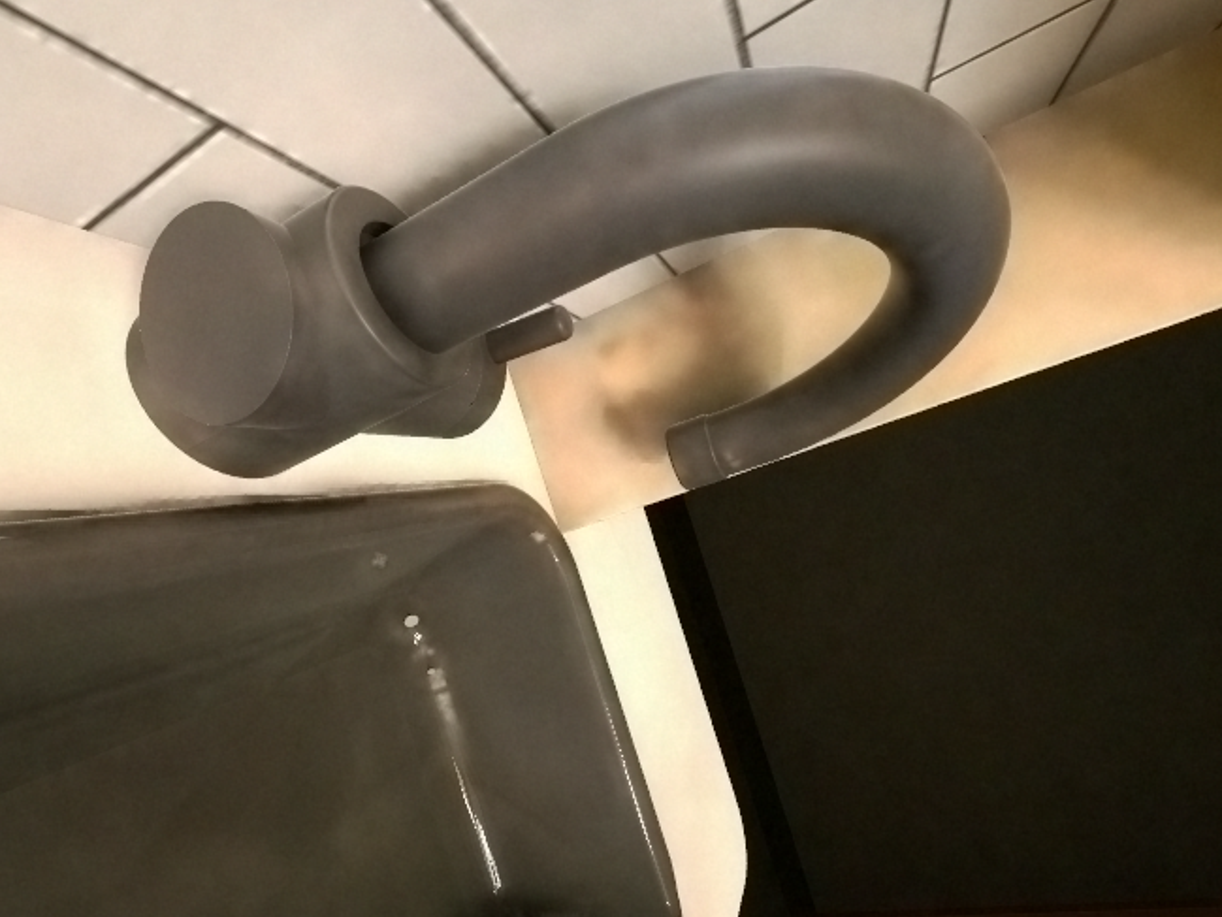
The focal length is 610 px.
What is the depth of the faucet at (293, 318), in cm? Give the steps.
Physical span ≈ 3.9 cm
Edge pixels: (269, 218), (326, 449)
Span in pixels = sqrt((326 - 269)^2 + (449 - 218)^2) = 238 px
Depth = focal length * physical span / span in pixels = 610 * 3.9 / 238 = 10.0 cm
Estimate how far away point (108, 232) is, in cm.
10.8
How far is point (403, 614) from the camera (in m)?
0.222
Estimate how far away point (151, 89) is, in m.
0.084
